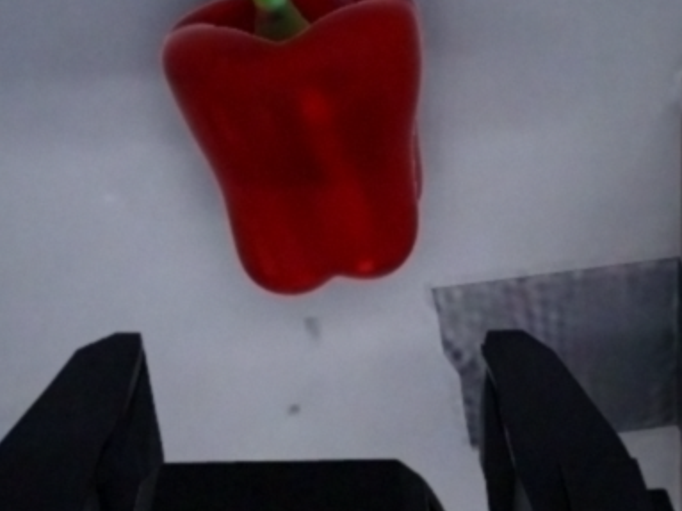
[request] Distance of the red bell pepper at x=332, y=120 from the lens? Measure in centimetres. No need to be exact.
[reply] About 20cm
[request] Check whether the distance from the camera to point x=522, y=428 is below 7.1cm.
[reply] No
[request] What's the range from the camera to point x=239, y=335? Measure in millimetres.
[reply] About 269mm
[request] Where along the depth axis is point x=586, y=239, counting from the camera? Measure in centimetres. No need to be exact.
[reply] About 26cm
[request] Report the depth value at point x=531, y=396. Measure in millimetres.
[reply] About 157mm
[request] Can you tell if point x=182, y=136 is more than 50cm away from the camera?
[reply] No
